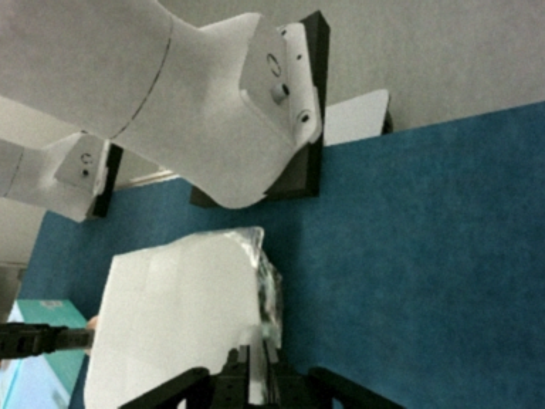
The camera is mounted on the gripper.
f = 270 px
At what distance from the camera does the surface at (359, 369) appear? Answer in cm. Around 20cm.
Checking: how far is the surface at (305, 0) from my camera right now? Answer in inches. 60in from the camera.
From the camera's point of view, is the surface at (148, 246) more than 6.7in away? yes
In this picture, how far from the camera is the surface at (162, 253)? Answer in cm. About 25cm.
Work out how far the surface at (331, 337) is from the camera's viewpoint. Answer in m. Depth: 0.22m.
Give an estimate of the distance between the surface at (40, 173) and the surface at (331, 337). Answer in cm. Roughly 59cm in a straight line.
